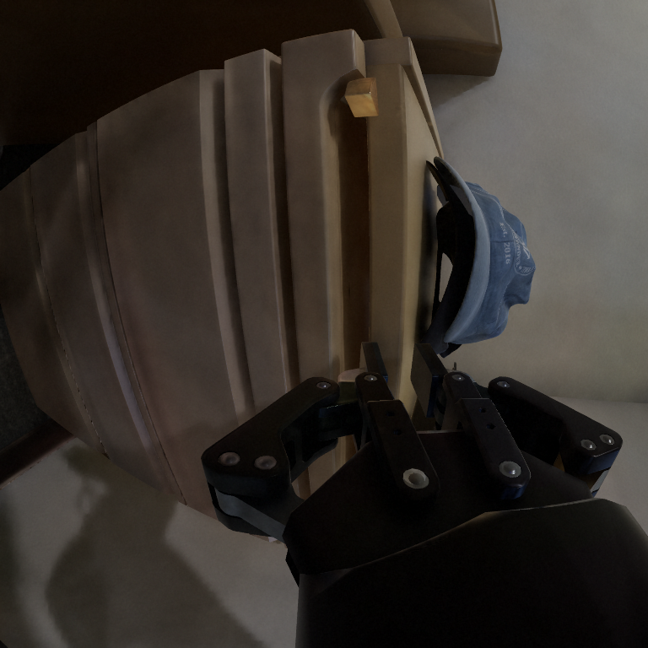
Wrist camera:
Estimate depth: the cabinet drawer seen at (27,286). Tell me briefly. The camera is 12.2 in from the cabinet drawer seen at (27,286).
Can you tell how far the light blue cap seen at (499,274) is from the camera? Tell me briefly. Somewhere near 10.4 in.
Work out how much farther point (642,332) lies from the camera than point (163,636) does. Tell me briefly. It's 11.9 in farther away.
